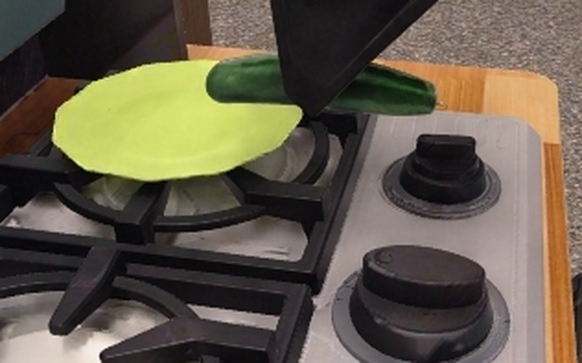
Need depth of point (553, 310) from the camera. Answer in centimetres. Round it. Somewhere near 27cm.
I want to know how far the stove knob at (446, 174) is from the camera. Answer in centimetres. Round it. Approximately 30cm.
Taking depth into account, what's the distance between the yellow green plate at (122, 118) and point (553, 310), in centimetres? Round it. About 19cm, straight-line.
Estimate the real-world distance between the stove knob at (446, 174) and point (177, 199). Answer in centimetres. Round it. 11cm
